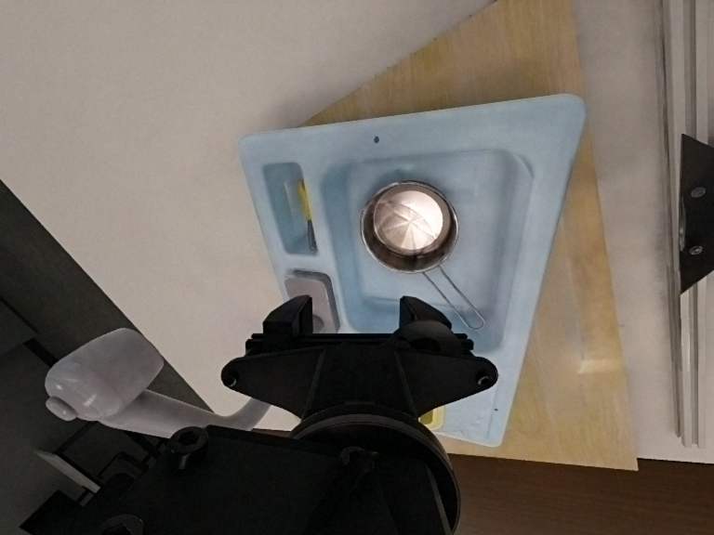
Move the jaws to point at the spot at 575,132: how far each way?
5.5 inches to the right, 4.4 inches up
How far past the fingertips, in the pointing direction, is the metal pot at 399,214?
~5.7 inches
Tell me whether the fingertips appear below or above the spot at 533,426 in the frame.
above
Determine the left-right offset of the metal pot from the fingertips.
1.8 inches to the right
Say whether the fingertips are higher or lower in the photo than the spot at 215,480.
higher
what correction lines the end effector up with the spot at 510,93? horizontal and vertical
5.3 inches to the right, 6.6 inches up
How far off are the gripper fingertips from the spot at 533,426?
~17.5 inches
